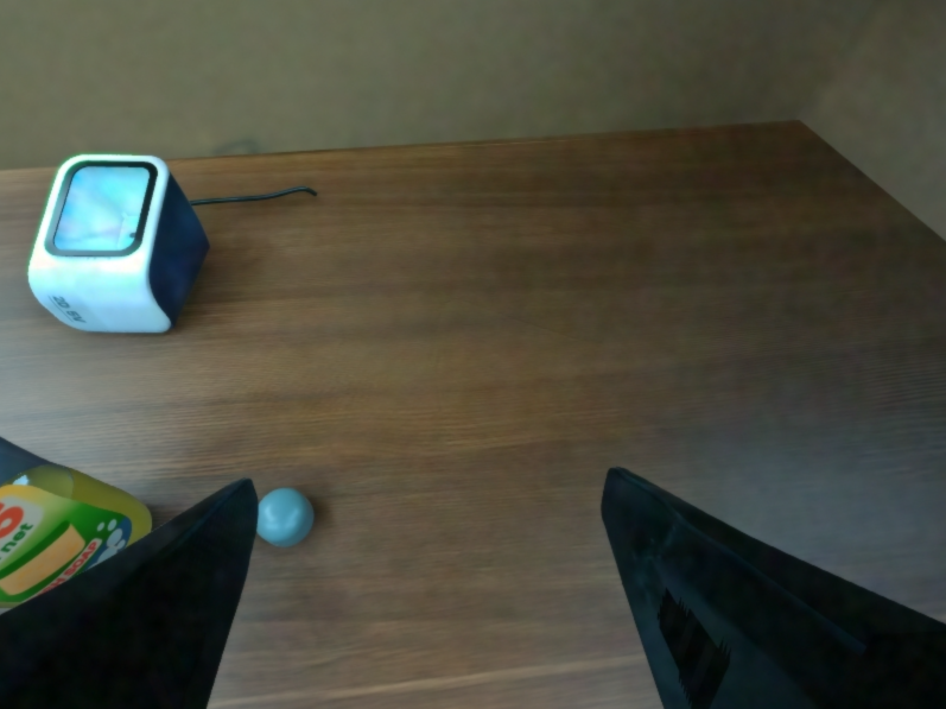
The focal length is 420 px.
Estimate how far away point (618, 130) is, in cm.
53.3
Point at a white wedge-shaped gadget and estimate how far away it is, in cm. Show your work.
Location: (148, 252)
Edge pixels: (96, 331), (150, 155)
Apparent size = √((150 − 96)² + (331 − 155)²) = 184 px
Real size ≈ 14.6 cm
Depth = focal length × real size ÷ apparent size = 420 × 14.6 ÷ 184 = 33.3 cm
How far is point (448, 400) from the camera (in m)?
0.307
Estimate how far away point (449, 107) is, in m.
0.485
